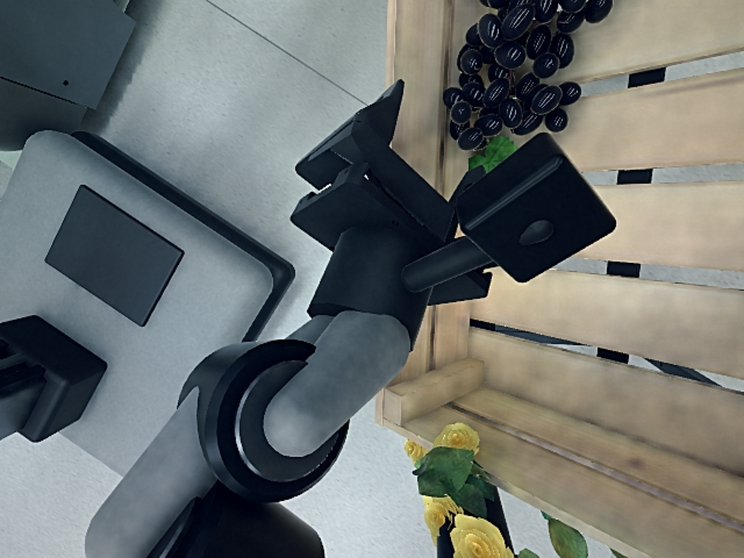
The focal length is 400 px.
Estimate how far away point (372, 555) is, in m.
0.901
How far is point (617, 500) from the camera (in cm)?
25.6
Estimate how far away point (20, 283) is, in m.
0.685
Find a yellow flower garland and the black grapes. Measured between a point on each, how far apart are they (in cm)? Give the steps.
Yellow flower garland: pixel (437, 476), depth ≈ 28.0 cm
Black grapes: pixel (501, 30), depth ≈ 30.3 cm
Difference in the image plane ≈ 32.6 cm
Depth difference = 30.3 - 28.0 = 2.3 cm
Distance = √(difference in the image plane² + depth difference²) = √(32.6² + 2.3²) = 32.7 cm
